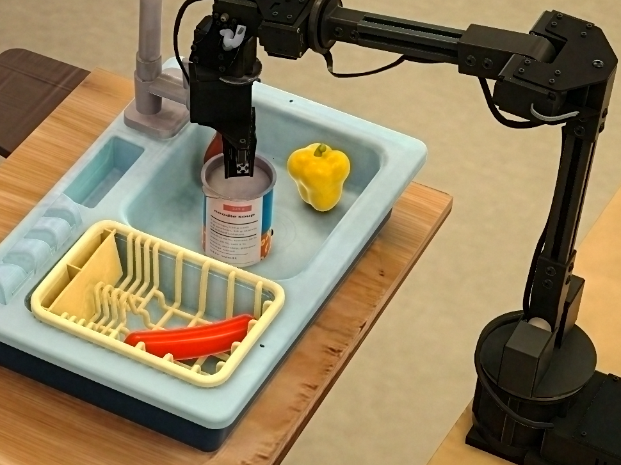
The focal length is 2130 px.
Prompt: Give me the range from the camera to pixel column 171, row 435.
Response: 1.76 m

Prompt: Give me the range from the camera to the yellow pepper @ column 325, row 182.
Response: 1.91 m

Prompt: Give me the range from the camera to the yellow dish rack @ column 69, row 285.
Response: 1.77 m

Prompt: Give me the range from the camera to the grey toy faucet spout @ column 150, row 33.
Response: 1.87 m

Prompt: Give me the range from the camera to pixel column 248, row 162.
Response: 1.75 m

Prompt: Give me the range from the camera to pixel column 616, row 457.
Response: 1.75 m

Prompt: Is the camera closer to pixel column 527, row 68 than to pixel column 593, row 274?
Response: Yes

